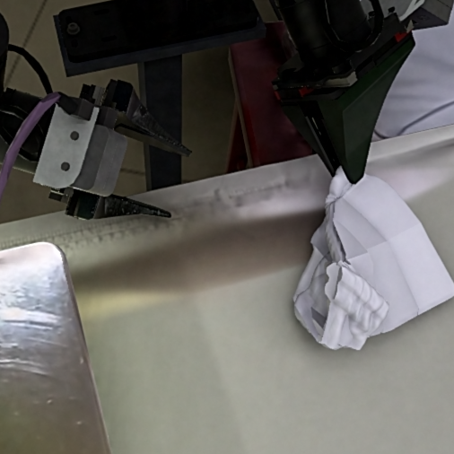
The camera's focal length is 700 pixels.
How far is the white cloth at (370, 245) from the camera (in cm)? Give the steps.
Real size ≈ 10.7 cm
Edges: (296, 287), (418, 219)
Size in the image = sqrt((418 - 296)^2 + (287 - 219)^2) = 140 px
Distance from the camera = focal length * real size / size in the image = 700 * 10.7 / 140 = 53.5 cm
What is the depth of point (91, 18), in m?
0.722
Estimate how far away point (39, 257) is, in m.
0.474
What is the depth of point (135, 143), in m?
1.575
